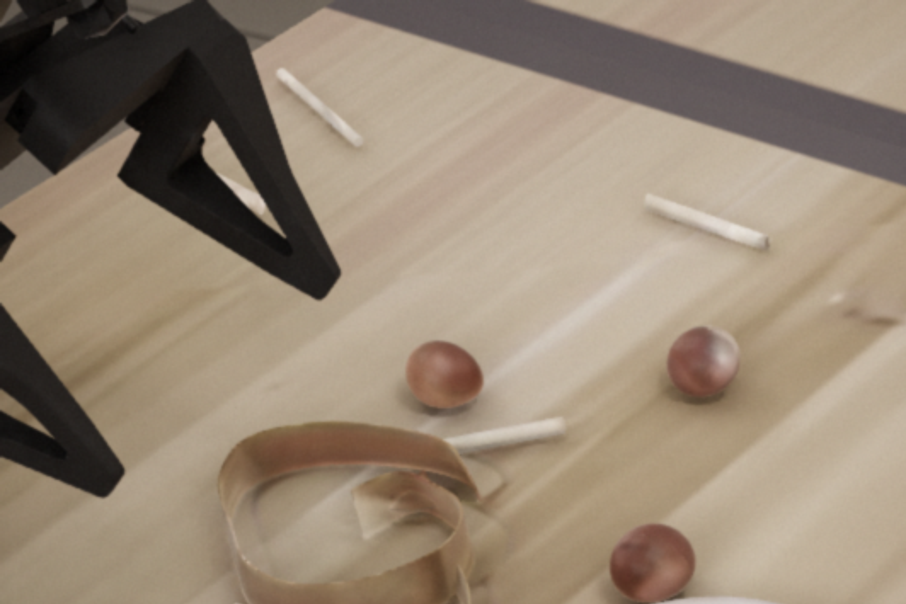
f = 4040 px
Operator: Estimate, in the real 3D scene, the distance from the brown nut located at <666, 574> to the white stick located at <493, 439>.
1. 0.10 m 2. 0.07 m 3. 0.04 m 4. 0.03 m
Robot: 1. 0.10 m
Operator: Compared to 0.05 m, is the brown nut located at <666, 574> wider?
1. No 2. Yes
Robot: 1. No
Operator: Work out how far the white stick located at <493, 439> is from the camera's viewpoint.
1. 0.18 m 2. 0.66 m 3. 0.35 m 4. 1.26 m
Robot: 4. 1.26 m
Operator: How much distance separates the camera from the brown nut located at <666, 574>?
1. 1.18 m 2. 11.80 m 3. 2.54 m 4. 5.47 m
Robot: 1. 1.18 m
